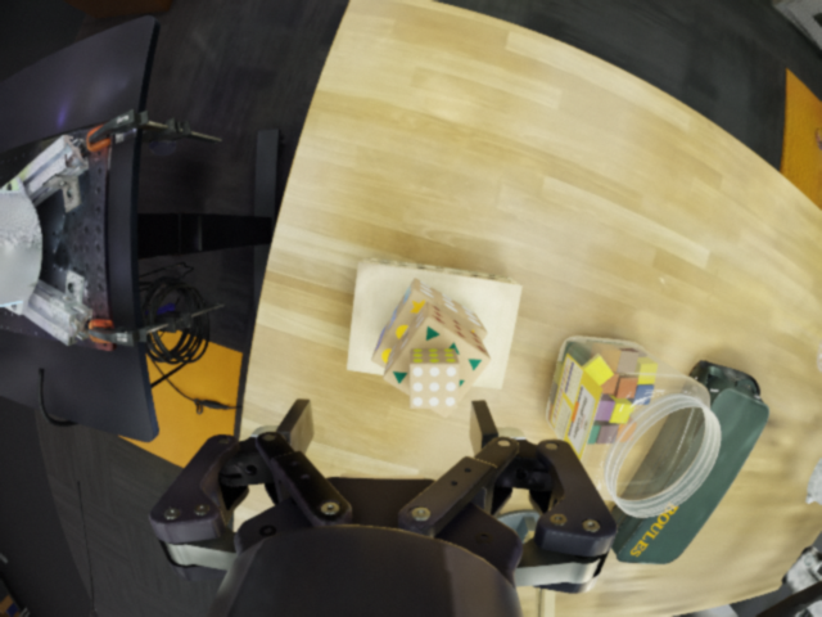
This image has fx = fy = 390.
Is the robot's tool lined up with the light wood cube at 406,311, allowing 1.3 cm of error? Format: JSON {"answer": false}
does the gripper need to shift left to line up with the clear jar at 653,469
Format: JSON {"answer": false}
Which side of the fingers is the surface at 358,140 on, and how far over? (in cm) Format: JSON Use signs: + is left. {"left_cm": 4.7}
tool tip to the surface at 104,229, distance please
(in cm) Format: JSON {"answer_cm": 45.0}
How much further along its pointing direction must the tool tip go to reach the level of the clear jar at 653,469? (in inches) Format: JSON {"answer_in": 4.8}
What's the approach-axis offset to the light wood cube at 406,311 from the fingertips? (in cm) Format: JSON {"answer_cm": 11.1}
